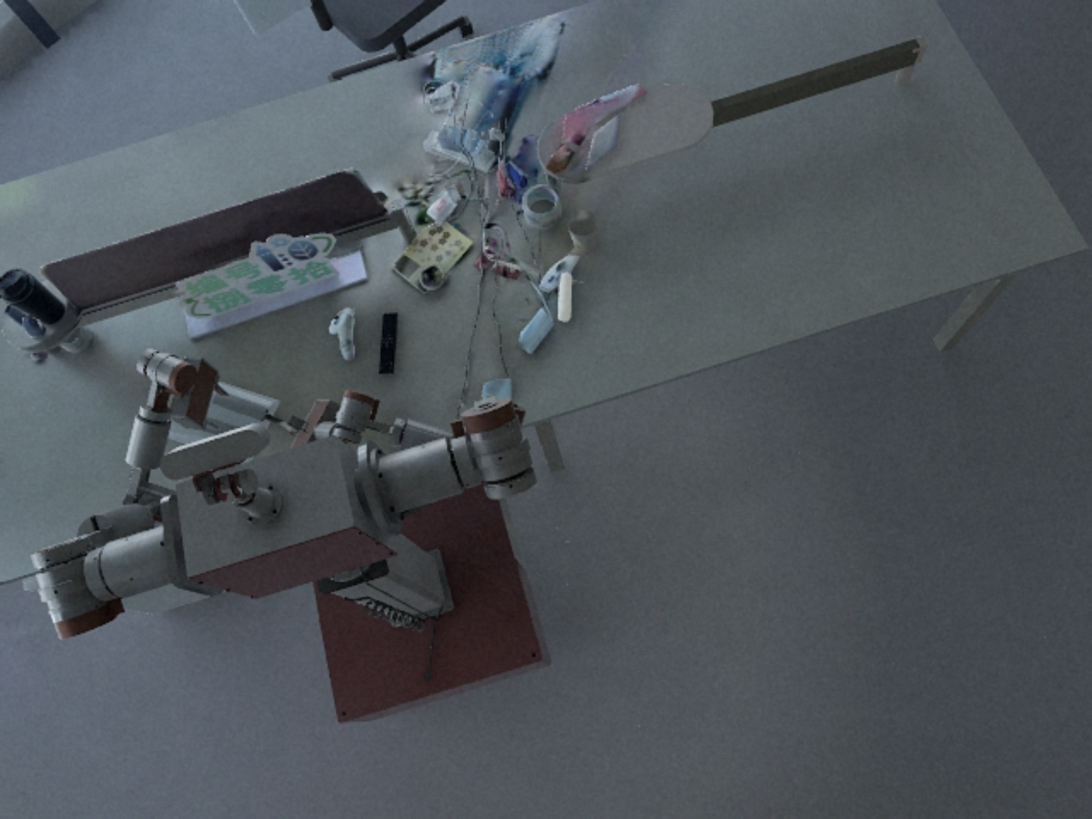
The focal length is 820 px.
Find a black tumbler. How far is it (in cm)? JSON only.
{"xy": [53, 307], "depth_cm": 201.6}
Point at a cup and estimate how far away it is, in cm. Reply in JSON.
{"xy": [582, 234], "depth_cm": 215.4}
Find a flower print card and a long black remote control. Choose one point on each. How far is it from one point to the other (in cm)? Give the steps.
Flower print card: pixel (449, 248), depth: about 217.7 cm
Long black remote control: pixel (391, 338), depth: about 209.2 cm
Gap across the image: about 28.3 cm
Depth gap = 217.7 - 209.2 = 8.5 cm
Straight-line distance = sqrt(gap across the image^2 + depth gap^2) = sqrt(28.3^2 + 8.5^2) = 29.5 cm
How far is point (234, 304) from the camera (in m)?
2.15
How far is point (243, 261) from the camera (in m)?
2.00
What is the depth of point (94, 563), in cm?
141.2
